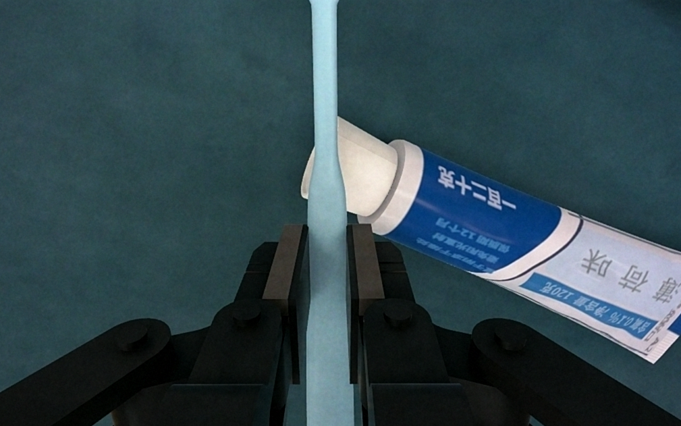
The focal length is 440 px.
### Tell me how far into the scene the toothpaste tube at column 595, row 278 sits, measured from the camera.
18.0 cm

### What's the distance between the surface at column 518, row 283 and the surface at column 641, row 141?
7.9 cm

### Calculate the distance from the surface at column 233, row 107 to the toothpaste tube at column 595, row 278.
16.1 cm

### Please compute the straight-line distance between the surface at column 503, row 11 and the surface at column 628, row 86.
5.9 cm

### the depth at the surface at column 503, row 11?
16.2 cm

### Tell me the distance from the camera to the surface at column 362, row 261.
9.9 cm

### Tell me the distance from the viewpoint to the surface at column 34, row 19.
16.1 cm

